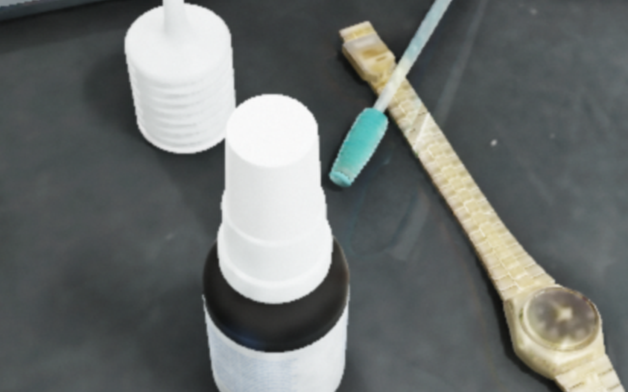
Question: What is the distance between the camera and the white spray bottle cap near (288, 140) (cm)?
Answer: approx. 25.4 cm

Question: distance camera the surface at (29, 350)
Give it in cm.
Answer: approx. 34.6 cm

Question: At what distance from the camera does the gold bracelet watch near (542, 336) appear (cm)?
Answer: approx. 33.8 cm

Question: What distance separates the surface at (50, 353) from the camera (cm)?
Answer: approx. 34.6 cm

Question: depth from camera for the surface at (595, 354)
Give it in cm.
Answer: approx. 33.7 cm

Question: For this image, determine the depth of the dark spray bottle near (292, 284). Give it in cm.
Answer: approx. 28.4 cm

